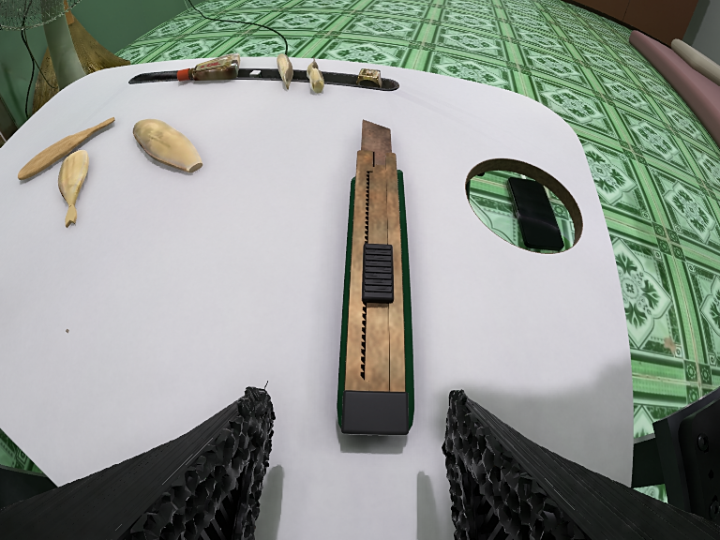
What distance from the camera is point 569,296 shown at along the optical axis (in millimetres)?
159

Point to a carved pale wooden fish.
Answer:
(69,167)

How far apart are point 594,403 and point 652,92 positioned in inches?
63.01

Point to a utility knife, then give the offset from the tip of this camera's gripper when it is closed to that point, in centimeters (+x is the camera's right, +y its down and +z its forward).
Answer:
(371,400), offset (0.5, 0.7, 2.5)

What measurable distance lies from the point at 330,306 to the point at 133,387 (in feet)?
0.318

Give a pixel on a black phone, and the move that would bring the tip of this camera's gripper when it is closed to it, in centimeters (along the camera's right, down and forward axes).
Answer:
(539, 230), offset (27.9, -10.1, 40.6)

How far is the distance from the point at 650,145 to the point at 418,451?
107.2 cm

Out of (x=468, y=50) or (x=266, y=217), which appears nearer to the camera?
(x=266, y=217)

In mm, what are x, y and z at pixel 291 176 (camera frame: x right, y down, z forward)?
(-40, -54, 198)

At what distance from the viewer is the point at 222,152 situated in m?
0.212

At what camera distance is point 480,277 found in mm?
164

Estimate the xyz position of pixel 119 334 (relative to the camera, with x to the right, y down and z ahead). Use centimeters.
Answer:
(-11.5, 3.1, 14.1)

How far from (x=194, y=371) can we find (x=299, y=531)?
7.7 centimetres

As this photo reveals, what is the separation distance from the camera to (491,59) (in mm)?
891

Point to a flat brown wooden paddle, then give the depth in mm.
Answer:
(54, 149), 214 mm

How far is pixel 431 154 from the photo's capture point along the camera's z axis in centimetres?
21.4

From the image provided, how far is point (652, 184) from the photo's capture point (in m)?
0.615

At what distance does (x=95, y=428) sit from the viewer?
4.52 inches

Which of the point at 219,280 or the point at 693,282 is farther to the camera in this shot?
the point at 693,282

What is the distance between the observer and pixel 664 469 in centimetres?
11.4

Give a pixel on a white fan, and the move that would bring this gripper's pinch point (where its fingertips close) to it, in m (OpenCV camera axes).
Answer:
(61,37), offset (-0.770, -0.638, 0.446)

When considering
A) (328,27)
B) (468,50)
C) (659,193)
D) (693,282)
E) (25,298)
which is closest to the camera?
(25,298)
